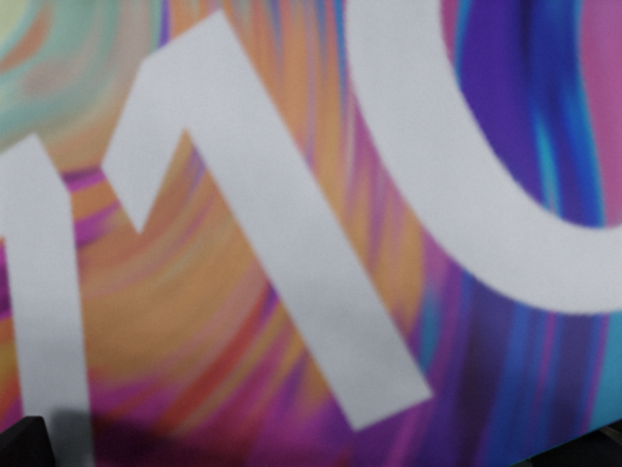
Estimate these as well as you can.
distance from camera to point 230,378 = 0.099 m.
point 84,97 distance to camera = 0.097 m.
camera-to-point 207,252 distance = 0.097 m.
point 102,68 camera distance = 0.096 m.
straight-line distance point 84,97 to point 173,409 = 0.057 m.
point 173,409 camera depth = 0.102 m.
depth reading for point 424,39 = 0.087 m.
